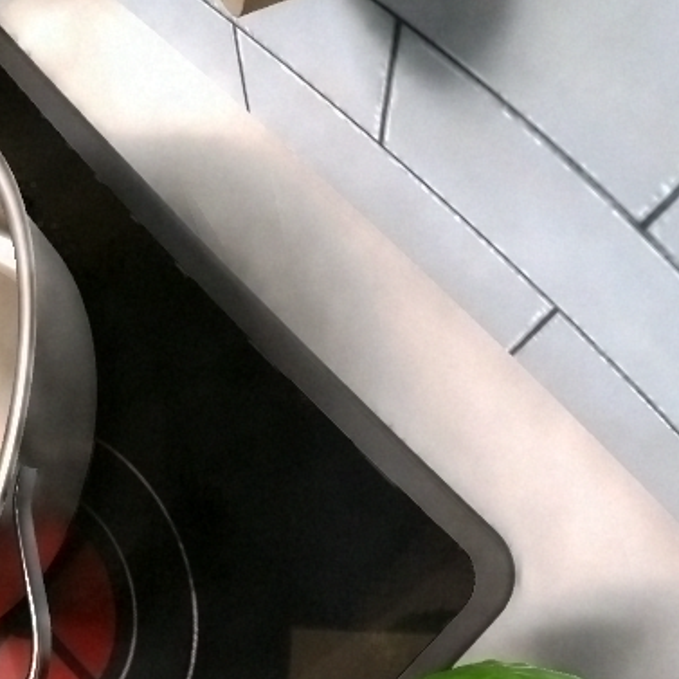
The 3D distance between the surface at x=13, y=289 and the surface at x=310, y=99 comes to eighty-nine millimetres.
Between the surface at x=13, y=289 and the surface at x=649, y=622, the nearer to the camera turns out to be the surface at x=649, y=622.
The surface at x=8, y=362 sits one hundred fifty-one millimetres from the camera.
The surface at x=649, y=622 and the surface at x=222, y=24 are one hundred eighty-one millimetres apart.
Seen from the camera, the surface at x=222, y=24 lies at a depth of one hundred forty-four millimetres.
